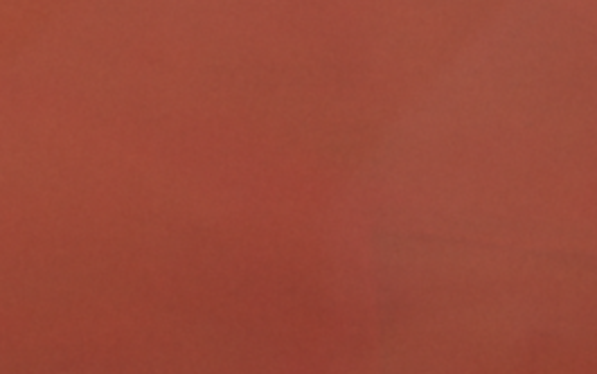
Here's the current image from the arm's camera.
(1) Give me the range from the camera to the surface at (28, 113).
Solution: 7.6 cm.
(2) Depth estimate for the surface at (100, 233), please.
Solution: 7.7 cm.
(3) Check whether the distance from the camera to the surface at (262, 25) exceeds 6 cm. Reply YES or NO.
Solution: YES.
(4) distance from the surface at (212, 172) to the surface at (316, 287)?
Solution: 0.8 cm.
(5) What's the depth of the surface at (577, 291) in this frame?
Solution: 7.7 cm.
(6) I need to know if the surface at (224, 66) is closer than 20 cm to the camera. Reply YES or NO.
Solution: YES.
